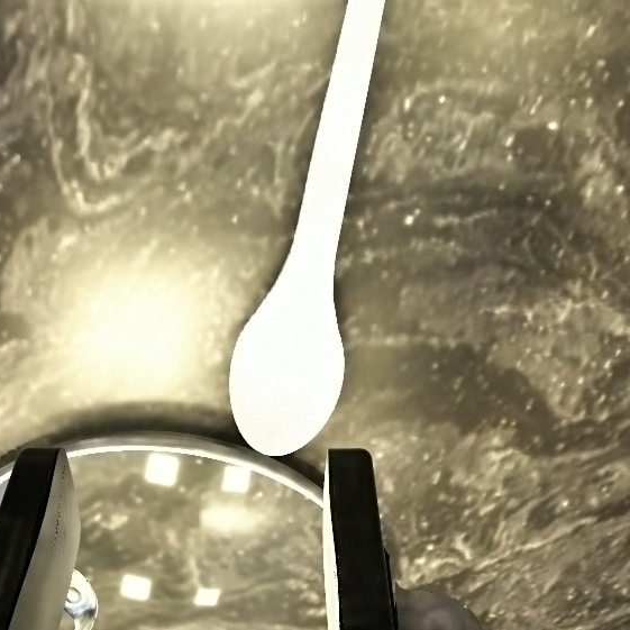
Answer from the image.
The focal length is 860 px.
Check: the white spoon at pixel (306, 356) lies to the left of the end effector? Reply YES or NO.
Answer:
NO
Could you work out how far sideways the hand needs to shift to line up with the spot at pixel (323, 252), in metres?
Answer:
0.027 m to the right
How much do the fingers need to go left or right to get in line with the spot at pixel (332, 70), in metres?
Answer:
0.027 m to the right
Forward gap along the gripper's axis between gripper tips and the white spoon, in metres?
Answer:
About 0.102 m
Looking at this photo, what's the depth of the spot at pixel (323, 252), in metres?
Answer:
About 0.234 m
